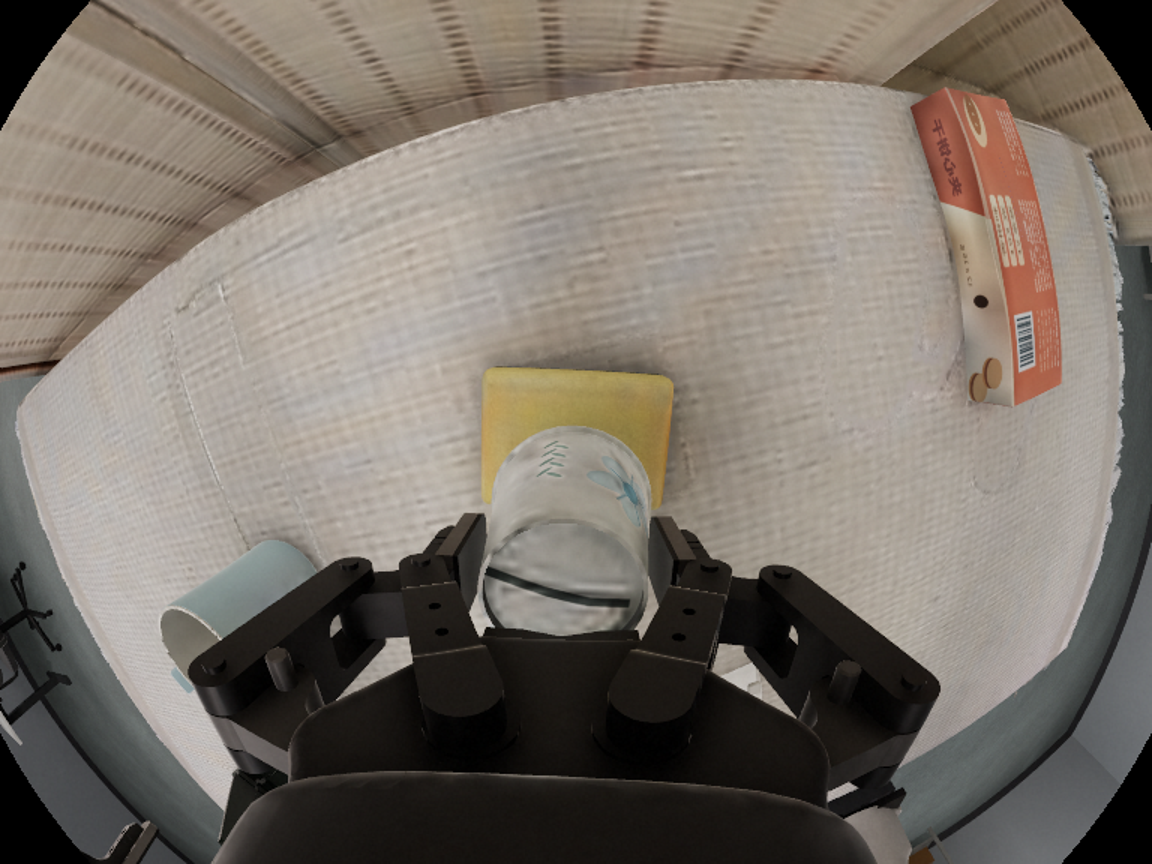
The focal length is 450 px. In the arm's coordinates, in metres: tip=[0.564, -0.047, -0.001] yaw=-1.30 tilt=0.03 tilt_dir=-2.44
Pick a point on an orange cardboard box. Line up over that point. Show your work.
Orange cardboard box: pixel (993, 203)
Where the gripper would land: (568, 475)
Gap right in the image ≈ 0.282 m
Gap up in the image ≈ 0.185 m
Image right, in the arm's axes = (cos(yaw), sin(yaw)) = (cos(-1.30), sin(-1.30)) = (0.267, -0.964)
Image up, in the arm's axes = (-sin(yaw), cos(yaw)) = (0.964, 0.267)
Move = gap right × image right + gap up × image up = 0.282 × (0.267, -0.964) + 0.185 × (0.964, 0.267) = (0.254, -0.222) m
New position = tip + move = (0.564, -0.047) + (0.254, -0.222) = (0.818, -0.269) m
Distance to move = √(0.254² + (-0.222)²) = 0.337 m
Lined up before moving (within 0.02 m)? 0.337 ≥ 0.02, so no
